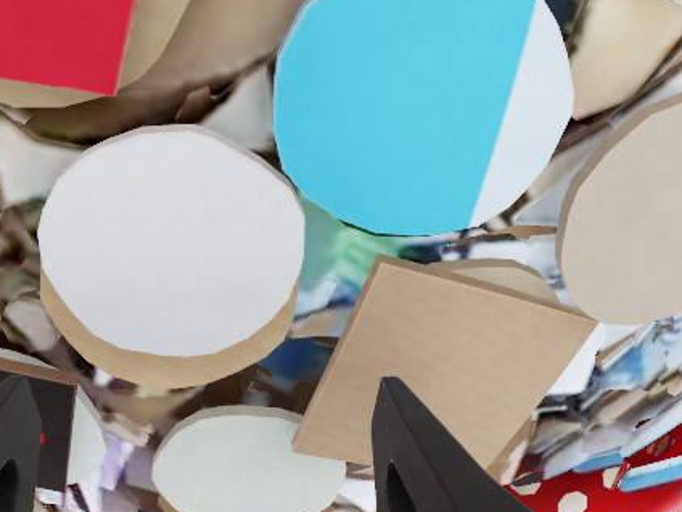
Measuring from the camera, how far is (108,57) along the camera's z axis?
0.098 m

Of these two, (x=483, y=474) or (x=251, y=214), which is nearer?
(x=483, y=474)

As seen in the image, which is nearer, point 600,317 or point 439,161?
point 439,161

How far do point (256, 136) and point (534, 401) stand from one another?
0.097m

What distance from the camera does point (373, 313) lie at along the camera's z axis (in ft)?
0.423

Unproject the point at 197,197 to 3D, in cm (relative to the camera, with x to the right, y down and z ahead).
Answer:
(-2.7, -1.1, 11.2)

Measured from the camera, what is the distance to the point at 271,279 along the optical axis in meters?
0.124

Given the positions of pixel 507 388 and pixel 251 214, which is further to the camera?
pixel 507 388

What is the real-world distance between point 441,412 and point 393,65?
0.288ft

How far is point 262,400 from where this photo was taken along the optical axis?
16.1cm

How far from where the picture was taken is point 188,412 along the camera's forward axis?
0.158 metres

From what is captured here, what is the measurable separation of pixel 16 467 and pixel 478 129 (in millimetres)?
101

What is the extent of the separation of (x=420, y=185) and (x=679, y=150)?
0.055 m

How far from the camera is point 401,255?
13.7cm

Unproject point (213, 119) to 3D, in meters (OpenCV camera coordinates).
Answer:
(-0.024, -0.027, 0.116)

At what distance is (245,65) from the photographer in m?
0.114

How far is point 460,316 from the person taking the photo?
13.3cm
